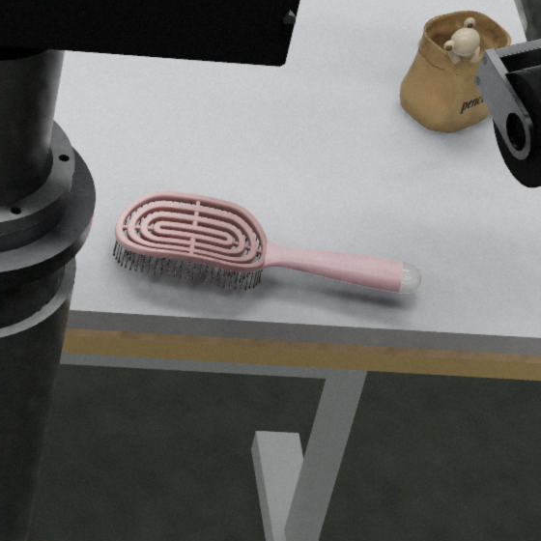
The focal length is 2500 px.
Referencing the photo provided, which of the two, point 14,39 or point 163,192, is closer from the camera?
point 14,39

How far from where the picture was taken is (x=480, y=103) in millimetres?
2115

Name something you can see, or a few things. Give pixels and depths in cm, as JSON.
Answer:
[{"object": "pink hairbrush", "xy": [368, 271], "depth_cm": 190.5}]

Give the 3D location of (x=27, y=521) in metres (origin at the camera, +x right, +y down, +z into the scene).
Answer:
(-0.160, 0.165, 1.648)

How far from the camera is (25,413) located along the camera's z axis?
1.546m

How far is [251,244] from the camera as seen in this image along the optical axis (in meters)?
1.909

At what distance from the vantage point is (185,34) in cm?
133.9

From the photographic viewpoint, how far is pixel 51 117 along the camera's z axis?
144.5 centimetres

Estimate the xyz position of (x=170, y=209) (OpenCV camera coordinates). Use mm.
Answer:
(-77, -47, 1914)

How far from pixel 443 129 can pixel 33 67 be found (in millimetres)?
770

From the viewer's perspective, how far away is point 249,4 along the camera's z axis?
133.2cm

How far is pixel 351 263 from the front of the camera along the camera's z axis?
75.09 inches

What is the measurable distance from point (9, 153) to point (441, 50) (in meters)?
0.720

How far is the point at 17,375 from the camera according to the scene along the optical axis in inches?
59.55

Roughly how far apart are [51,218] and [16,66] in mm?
118

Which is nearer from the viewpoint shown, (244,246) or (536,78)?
(536,78)

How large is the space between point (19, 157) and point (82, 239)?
0.245 ft

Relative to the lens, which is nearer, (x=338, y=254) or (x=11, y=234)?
(x=11, y=234)
